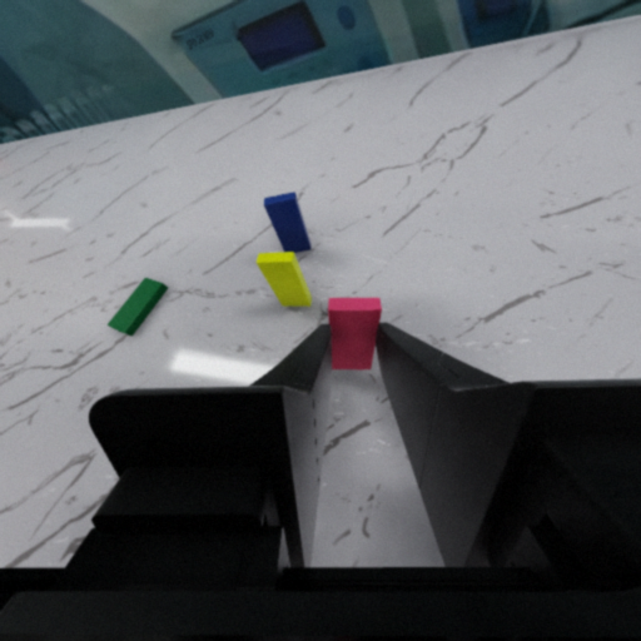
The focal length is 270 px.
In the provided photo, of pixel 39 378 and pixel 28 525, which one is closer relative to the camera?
pixel 28 525

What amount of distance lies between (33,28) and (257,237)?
27.14 inches

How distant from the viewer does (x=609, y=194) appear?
0.556 feet

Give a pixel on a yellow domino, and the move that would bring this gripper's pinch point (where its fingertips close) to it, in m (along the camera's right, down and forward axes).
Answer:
(292, 286), offset (-0.028, -0.026, 0.042)

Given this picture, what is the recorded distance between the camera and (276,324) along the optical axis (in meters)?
0.171

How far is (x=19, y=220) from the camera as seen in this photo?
0.305 metres

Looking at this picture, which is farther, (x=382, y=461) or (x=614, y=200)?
(x=614, y=200)

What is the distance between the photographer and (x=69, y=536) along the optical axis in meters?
0.135

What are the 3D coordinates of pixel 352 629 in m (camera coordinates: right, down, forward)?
(0.003, 0.028, 0.025)

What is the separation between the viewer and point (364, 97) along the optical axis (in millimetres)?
287

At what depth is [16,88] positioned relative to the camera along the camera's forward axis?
1.783 feet

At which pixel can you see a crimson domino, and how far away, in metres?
[356, 333], 0.109 metres

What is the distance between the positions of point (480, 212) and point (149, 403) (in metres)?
0.214

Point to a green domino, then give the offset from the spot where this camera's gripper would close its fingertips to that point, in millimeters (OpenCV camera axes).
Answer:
(123, 316), offset (-152, -9, 80)

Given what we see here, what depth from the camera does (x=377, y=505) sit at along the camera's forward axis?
116 mm

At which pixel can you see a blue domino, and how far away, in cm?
(289, 210), 16.5 cm

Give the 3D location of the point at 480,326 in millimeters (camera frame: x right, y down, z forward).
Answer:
(86, 3, 145)

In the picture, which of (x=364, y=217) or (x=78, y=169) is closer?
(x=364, y=217)

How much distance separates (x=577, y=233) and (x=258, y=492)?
0.712 feet

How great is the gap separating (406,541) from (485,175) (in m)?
0.232

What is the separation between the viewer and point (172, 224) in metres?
0.245
